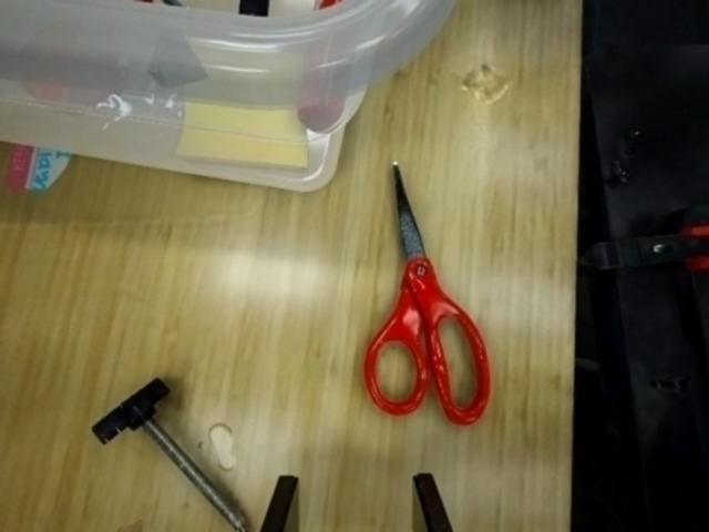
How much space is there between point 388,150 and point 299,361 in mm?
148

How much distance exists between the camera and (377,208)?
196 millimetres

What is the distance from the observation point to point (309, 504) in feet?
0.56

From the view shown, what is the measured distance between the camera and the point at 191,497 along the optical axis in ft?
0.55

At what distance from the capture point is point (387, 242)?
0.19m

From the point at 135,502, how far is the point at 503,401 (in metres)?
0.22

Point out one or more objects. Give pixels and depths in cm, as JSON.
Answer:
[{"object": "red scissors", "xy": [418, 294], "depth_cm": 17.8}]

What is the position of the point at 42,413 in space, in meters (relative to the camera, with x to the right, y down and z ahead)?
(-0.176, 0.084, 0.170)

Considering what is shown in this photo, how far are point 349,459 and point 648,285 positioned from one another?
0.785 ft

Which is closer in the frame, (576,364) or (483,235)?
(483,235)

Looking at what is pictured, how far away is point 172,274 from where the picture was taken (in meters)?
0.18

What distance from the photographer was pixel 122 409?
14.1 centimetres

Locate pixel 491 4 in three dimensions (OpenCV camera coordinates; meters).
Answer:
(0.100, -0.191, 0.220)

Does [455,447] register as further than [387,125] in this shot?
No

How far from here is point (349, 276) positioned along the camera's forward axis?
0.620ft

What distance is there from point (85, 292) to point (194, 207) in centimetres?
8.0

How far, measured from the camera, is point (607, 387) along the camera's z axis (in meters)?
0.23

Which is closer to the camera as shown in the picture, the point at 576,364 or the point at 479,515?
the point at 479,515
